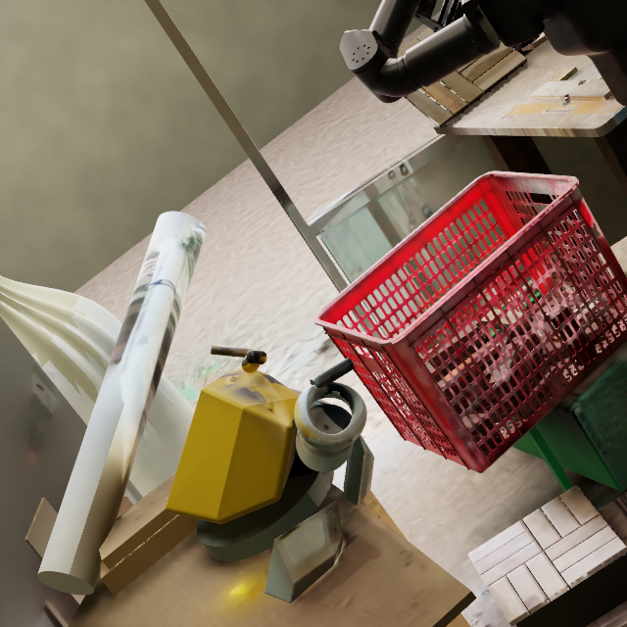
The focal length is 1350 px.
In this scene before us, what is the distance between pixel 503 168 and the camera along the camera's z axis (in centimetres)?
352.0

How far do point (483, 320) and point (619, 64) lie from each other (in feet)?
2.872

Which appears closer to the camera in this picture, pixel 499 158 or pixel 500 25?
pixel 500 25

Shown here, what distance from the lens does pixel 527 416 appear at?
10.125 ft

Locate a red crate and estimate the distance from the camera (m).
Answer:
(422, 385), 2.953 m

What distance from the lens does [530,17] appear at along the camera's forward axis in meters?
2.589

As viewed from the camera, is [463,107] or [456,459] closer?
[456,459]

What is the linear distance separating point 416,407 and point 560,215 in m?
0.540

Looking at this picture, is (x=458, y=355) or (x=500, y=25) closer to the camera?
(x=500, y=25)

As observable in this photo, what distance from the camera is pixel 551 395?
3.130 meters

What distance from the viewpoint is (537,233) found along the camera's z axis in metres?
3.017

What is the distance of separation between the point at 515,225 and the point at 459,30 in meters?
0.909

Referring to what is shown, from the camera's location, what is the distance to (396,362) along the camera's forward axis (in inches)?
116.52

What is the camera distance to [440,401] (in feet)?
9.749

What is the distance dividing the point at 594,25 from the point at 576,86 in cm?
52.3

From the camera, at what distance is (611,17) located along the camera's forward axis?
2.568 meters

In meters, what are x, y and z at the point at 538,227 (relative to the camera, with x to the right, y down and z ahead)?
(0.502, -0.191, 3.016)

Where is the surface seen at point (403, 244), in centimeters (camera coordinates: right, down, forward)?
(22.1, -17.0, 333.5)
